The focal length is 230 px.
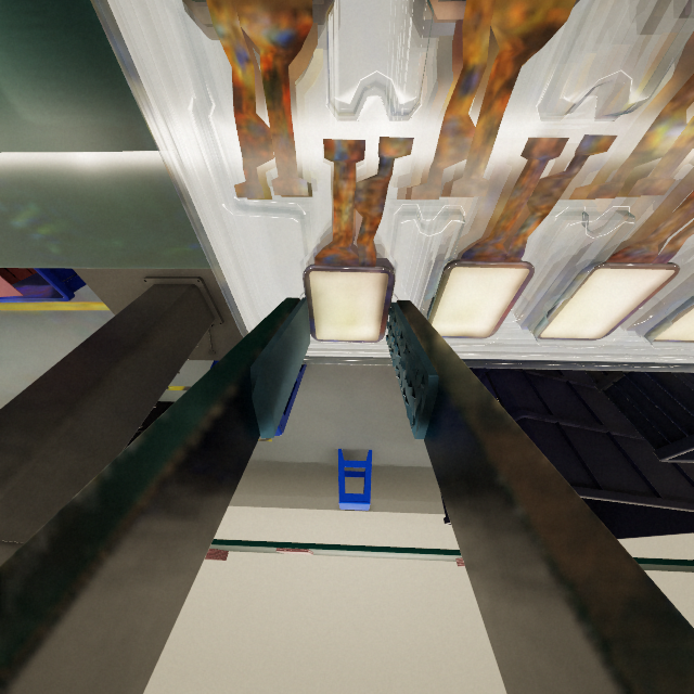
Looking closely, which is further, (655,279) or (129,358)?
(129,358)

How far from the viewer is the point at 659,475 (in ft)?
2.543

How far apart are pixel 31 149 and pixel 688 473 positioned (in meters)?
1.650

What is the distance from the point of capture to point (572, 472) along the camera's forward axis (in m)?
0.685

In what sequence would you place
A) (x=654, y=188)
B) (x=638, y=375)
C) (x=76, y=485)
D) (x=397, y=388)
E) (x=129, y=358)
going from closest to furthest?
1. (x=654, y=188)
2. (x=76, y=485)
3. (x=129, y=358)
4. (x=638, y=375)
5. (x=397, y=388)

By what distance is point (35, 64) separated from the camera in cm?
9.1

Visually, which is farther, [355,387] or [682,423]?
[355,387]

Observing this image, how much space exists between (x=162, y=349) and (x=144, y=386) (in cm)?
9.3

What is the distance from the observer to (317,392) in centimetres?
157.3

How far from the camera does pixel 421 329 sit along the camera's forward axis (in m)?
0.065

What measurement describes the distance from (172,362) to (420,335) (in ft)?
2.298

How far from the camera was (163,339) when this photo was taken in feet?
1.811

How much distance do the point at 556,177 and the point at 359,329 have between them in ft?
0.250

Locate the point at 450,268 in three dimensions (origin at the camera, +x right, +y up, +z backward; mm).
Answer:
(38, 29, -84)

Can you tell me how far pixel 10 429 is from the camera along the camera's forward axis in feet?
1.165

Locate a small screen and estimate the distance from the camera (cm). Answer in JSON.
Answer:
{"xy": [363, 301], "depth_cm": 9.0}

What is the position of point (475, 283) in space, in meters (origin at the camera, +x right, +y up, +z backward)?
(0.050, 0.025, -0.088)

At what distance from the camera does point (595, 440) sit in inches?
31.83
